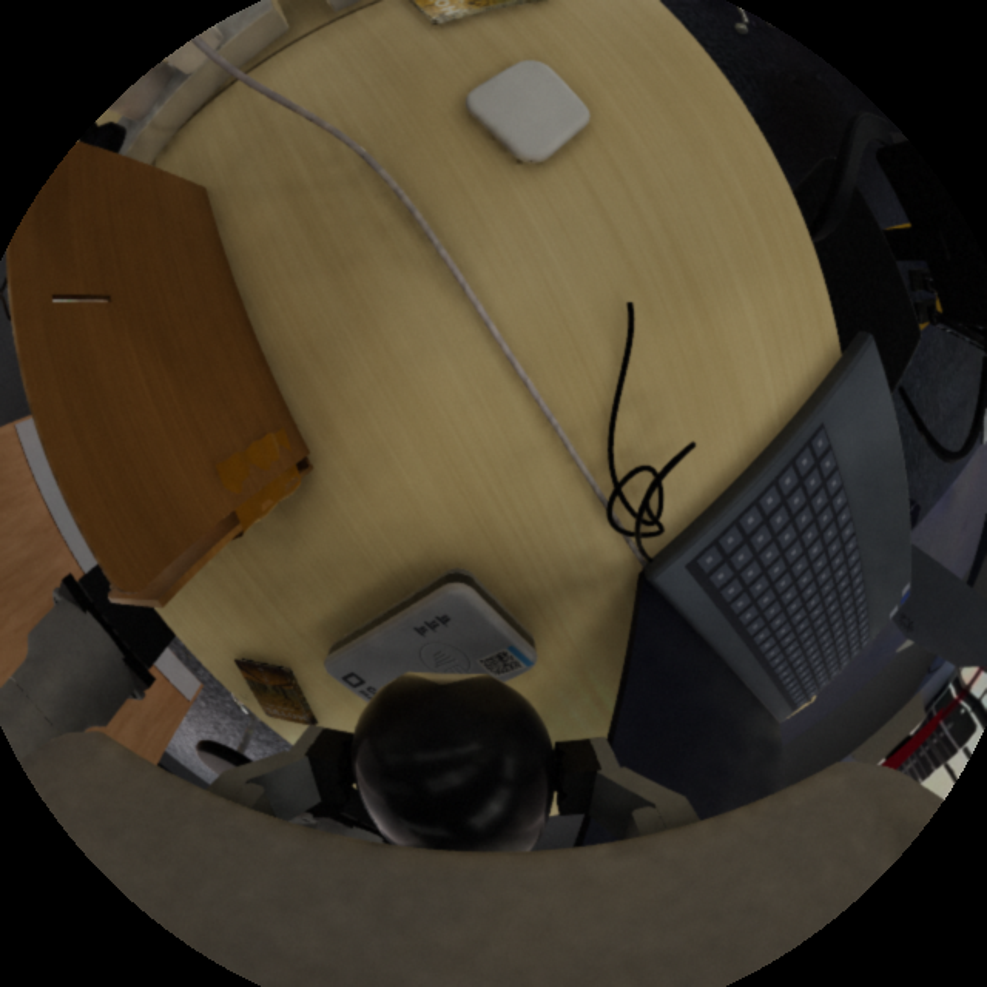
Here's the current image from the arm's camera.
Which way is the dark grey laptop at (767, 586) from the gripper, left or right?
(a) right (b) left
a
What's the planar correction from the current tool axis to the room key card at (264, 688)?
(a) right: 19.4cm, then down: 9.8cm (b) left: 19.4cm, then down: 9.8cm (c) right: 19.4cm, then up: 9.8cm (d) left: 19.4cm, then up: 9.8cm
b
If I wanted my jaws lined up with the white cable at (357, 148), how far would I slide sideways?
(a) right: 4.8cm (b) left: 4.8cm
b
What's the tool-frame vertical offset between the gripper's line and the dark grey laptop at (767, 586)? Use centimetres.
up: 1.0cm
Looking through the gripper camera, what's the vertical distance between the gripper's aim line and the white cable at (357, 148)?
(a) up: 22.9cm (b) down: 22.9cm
a
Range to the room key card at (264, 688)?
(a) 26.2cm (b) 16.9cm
a
